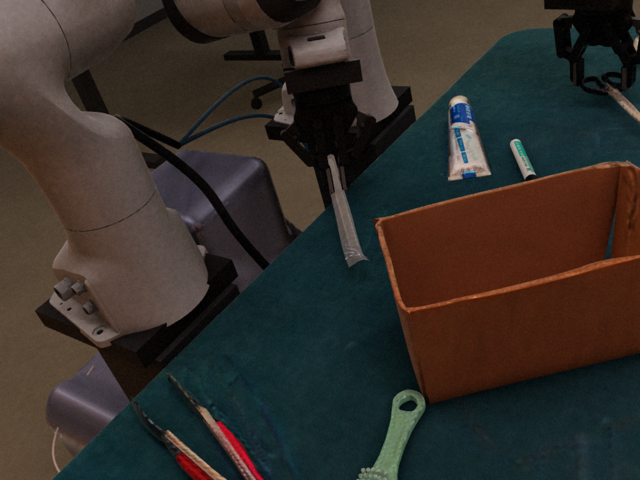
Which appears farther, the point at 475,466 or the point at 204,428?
the point at 204,428

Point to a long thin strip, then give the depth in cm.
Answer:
[341, 203], 82.6 cm

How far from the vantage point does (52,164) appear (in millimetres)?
614

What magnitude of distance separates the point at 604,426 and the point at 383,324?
0.239 metres

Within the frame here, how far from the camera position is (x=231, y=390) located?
65.4 centimetres

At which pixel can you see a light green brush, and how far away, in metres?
(395,445), 0.544 metres

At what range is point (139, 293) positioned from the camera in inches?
27.94

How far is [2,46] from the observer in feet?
1.729

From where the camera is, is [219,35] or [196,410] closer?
[196,410]

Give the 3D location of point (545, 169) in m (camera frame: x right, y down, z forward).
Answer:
(0.303, -0.095, 0.845)

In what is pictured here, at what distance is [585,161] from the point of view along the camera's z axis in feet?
2.749

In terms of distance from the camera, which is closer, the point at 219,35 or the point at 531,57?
the point at 219,35

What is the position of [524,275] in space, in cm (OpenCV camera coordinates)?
(21.6, 3.8, 66.8)

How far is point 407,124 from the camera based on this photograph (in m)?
1.097

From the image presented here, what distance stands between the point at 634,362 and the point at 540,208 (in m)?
0.164

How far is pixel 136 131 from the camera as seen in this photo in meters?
0.800

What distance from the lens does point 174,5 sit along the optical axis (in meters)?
0.727

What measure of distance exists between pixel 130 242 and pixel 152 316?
95 mm

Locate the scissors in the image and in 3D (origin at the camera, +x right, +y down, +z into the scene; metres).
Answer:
(618, 94), at (0.426, -0.208, 0.902)

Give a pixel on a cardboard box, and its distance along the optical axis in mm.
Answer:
(547,271), 667 mm

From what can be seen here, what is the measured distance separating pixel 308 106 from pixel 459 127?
0.837 feet
